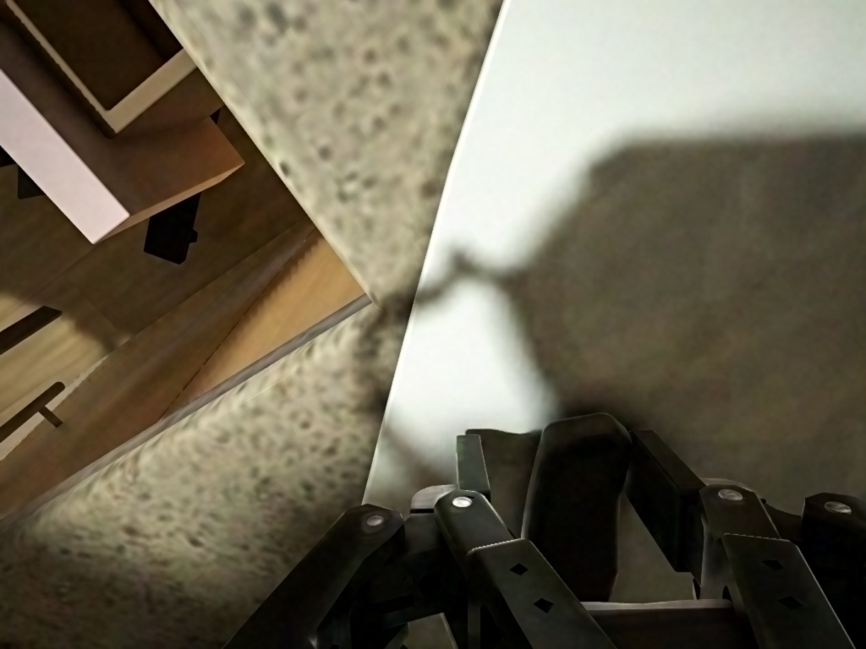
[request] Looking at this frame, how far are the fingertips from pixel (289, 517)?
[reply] 3.7 in
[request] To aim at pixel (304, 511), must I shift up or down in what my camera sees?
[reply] down
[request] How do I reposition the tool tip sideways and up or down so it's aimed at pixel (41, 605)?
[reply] 7.4 in left and 3.0 in down
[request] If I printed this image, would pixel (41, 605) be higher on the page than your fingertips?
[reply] no
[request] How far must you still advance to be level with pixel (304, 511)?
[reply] 0.8 in
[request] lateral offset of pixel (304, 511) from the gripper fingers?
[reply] 3.2 in left
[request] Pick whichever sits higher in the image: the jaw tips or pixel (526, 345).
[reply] pixel (526, 345)
